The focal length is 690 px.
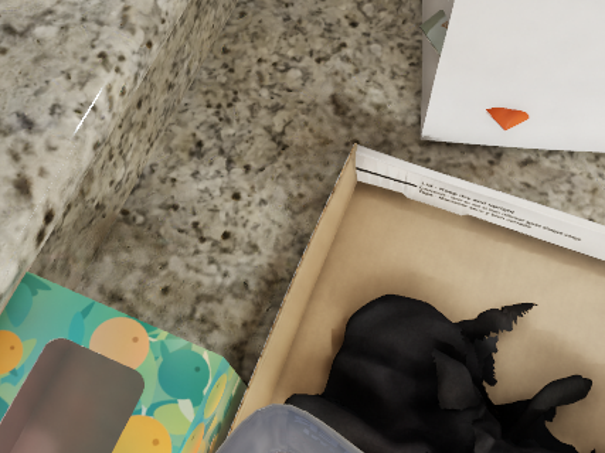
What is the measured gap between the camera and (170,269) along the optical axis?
0.465 meters

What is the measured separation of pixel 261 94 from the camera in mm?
516

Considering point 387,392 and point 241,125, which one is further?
point 241,125

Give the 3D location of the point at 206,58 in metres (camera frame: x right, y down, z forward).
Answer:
(-0.074, -0.128, 0.528)

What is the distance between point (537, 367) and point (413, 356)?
83 mm

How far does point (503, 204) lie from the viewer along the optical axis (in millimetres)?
444

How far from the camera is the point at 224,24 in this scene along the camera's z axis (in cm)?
53.8

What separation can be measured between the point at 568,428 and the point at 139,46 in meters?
0.341

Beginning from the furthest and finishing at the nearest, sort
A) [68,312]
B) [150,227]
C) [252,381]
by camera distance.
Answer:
[150,227] → [252,381] → [68,312]

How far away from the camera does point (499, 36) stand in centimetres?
39.7

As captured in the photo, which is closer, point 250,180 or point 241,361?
point 241,361

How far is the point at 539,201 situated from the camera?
1.578 ft

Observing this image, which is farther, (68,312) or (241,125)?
(241,125)

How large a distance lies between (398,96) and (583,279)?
0.182m

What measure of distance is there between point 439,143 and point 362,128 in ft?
0.187

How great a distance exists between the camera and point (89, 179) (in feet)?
1.380

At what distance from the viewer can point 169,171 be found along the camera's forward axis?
492 mm

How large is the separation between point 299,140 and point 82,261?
0.172 metres

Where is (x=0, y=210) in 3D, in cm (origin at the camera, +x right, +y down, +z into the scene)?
(-15.5, -0.8, 35.5)

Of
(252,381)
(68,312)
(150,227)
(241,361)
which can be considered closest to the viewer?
(68,312)

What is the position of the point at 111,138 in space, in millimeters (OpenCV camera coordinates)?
(-118, -55, 427)

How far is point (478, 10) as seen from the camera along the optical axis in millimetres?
381

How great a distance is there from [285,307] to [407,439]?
0.333 ft
